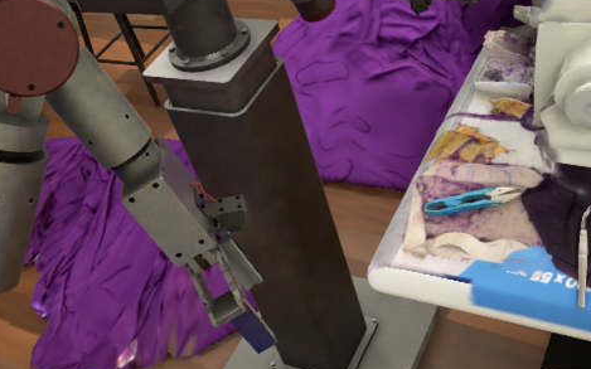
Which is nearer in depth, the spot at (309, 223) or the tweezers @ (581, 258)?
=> The tweezers @ (581, 258)
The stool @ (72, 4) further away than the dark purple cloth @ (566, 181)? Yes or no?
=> Yes
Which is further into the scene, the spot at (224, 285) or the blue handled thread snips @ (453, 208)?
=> The spot at (224, 285)
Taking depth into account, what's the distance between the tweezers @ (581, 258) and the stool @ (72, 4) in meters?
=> 2.08 meters
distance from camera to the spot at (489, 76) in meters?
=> 1.13 meters
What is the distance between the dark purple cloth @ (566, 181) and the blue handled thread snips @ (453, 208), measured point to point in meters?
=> 0.15 meters
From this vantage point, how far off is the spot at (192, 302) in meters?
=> 1.86 meters
